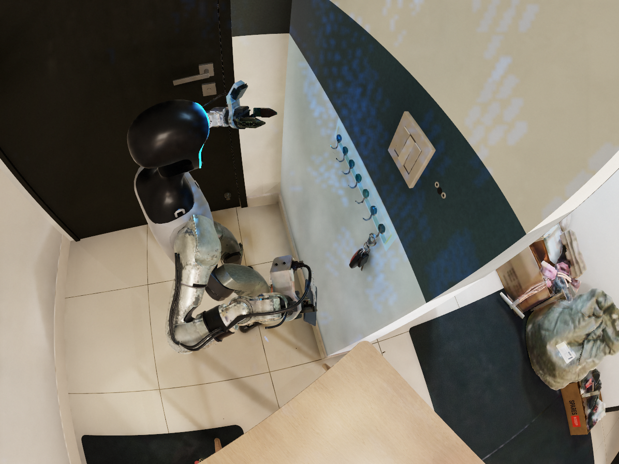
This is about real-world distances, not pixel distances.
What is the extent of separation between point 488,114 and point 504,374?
6.155ft

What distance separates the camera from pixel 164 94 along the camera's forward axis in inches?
38.57

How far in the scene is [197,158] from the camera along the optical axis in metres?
0.449

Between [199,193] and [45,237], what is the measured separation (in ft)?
5.055

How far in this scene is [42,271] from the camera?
1.166 m

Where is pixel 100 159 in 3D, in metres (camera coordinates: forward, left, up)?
(1.117, 1.019, 0.355)

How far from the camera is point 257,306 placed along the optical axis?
0.512 metres

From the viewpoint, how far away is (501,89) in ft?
0.739

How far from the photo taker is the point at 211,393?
4.075 feet

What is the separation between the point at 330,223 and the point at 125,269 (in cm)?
135.7

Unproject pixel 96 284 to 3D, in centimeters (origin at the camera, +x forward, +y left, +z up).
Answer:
(142.3, 131.2, -32.4)

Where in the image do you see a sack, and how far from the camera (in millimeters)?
[567,338], 1159 millimeters

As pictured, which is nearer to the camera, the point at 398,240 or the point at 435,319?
the point at 398,240

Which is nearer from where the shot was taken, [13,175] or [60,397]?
[13,175]

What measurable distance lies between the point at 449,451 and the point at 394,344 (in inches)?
35.05

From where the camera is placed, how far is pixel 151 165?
392 mm

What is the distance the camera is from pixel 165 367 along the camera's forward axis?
127.1 centimetres
